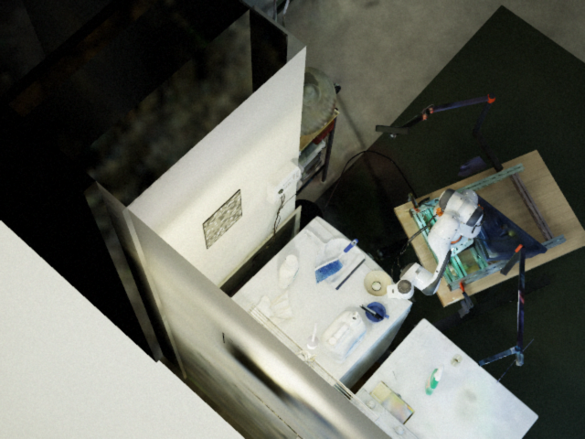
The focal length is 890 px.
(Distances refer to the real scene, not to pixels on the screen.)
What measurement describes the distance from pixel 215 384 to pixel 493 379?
1459 mm

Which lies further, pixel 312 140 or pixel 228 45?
pixel 312 140

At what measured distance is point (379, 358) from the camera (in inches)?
215.65

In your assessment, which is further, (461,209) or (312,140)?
(312,140)

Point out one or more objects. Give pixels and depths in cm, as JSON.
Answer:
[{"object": "blue cup", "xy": [381, 307], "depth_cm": 451.5}, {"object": "small white detergent bottle", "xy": [287, 276], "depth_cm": 442.2}, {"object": "large white detergent jug", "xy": [342, 334], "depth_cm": 420.8}, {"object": "napkin", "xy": [281, 301], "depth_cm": 450.2}, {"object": "cream bowl", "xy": [380, 277], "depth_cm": 457.8}]

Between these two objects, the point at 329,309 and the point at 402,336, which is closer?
the point at 329,309

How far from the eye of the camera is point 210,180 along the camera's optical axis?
3.513 meters

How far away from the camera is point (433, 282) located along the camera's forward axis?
4.217 meters

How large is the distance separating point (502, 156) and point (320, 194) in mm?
1279

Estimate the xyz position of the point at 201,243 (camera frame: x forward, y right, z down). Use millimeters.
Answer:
(3939, -405, 108)

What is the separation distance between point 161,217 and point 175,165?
297 millimetres

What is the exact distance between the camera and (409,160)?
5.997m

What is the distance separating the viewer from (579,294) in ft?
18.626

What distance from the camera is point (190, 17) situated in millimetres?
3853

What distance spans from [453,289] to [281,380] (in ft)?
5.431

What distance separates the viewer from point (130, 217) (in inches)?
123.83

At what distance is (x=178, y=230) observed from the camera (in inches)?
142.17

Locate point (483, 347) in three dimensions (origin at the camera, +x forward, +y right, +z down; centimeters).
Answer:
(552.5, 119.0, 79.6)
